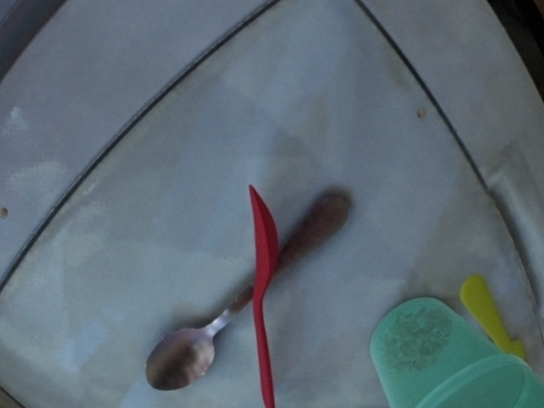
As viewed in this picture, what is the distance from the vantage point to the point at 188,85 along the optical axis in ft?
0.576

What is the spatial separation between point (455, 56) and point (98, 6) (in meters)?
0.213

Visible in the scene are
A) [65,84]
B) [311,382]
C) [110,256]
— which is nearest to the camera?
[65,84]

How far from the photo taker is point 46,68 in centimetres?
16.6

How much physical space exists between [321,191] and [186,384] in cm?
14.9

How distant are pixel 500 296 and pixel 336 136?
0.605 ft

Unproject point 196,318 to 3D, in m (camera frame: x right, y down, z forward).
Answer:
(-0.048, 0.072, 0.205)

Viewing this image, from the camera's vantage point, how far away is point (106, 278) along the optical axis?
7.79 inches

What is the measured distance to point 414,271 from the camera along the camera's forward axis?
0.679 ft

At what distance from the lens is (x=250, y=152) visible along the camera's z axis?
0.184 m

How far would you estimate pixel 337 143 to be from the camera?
185 millimetres

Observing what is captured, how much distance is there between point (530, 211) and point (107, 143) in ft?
0.979

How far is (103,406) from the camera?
0.745ft

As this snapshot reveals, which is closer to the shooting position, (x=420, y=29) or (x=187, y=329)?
(x=420, y=29)

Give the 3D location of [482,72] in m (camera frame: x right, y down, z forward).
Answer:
(0.133, -0.085, 0.181)

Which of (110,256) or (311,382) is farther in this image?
(311,382)

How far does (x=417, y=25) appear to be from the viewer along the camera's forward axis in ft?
0.566

